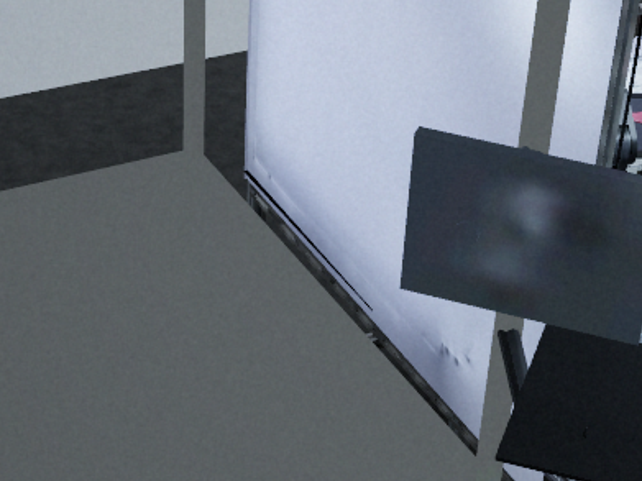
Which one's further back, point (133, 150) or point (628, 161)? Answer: point (133, 150)
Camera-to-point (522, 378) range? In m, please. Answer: 2.30
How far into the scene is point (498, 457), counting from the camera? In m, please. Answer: 2.13
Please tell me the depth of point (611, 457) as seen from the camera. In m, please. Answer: 2.12
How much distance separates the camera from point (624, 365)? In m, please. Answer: 2.19
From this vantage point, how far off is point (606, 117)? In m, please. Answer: 2.28
